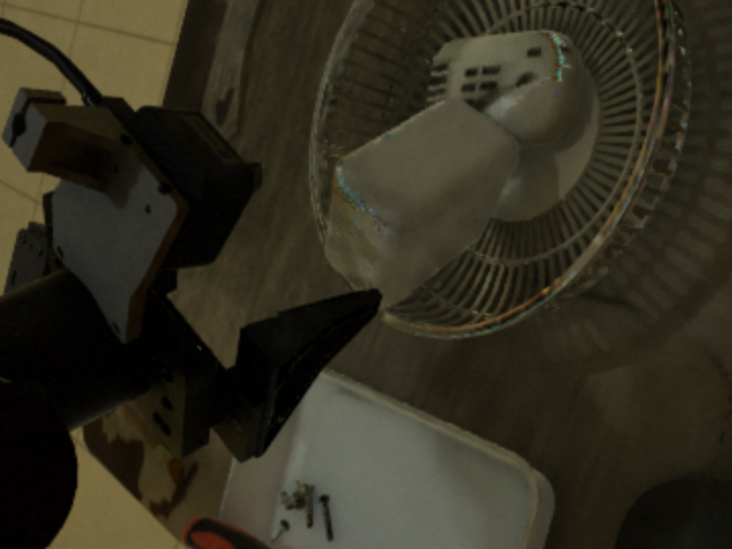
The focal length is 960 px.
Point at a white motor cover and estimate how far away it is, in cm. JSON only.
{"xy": [379, 238], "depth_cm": 43.6}
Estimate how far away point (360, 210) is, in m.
0.435
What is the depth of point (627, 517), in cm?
41.6
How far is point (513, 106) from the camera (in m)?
0.460
